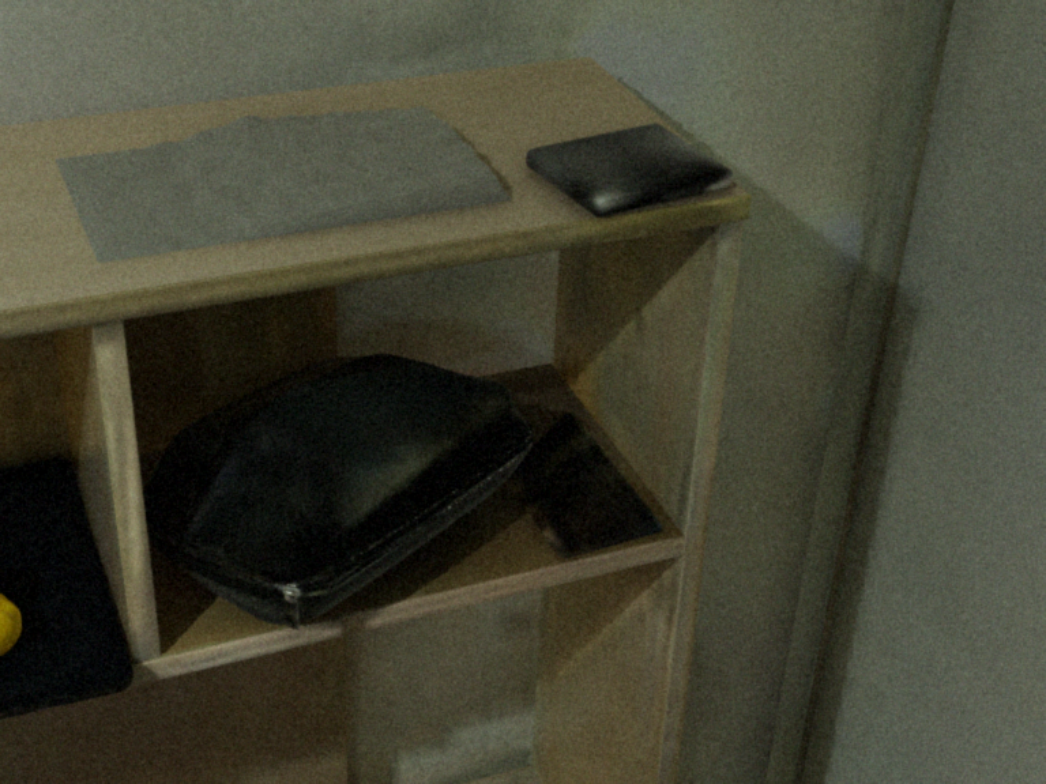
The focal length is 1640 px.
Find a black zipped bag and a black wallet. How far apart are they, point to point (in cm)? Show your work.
Black zipped bag: pixel (339, 466), depth ≈ 106.0 cm
Black wallet: pixel (589, 162), depth ≈ 104.5 cm
Difference in the image plane ≈ 25.2 cm
Depth difference = 106.0 - 104.5 = 1.5 cm
Straight-line distance = √(difference in the image plane² + depth difference²) = √(25.2² + 1.5²) = 25.2 cm
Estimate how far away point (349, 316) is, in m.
1.323
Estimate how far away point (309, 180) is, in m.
1.015
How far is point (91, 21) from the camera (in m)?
1.116
